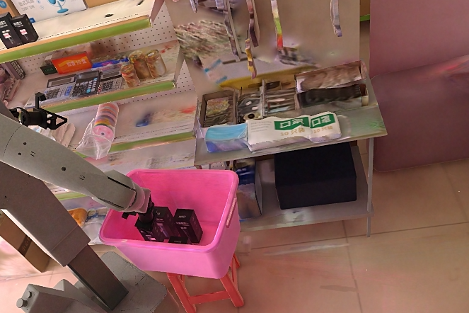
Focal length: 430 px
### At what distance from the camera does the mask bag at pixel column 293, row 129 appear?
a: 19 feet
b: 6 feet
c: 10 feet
b

